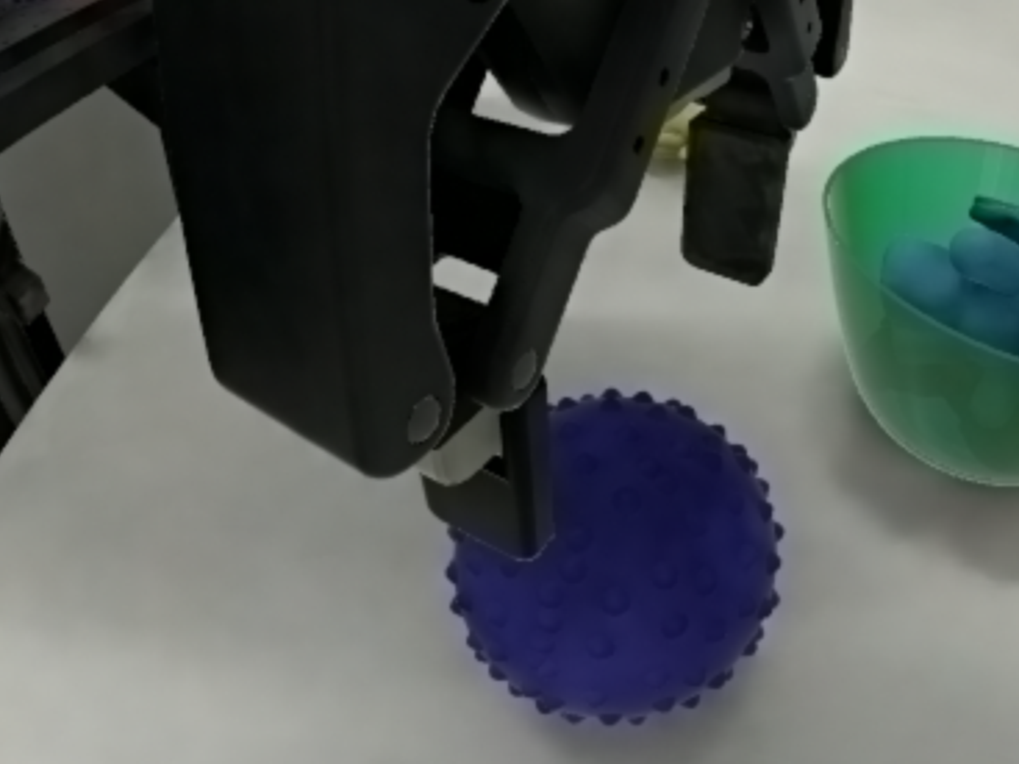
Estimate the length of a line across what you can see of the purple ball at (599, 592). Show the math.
True size ≈ 8.1 cm
Edge pixels: (514, 696), (727, 436)
Size in pixels = sqrt((727 - 514)^2 + (696 - 436)^2) = 336 px
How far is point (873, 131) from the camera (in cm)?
51.0
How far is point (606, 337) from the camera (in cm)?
34.5
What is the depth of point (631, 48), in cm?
9.1
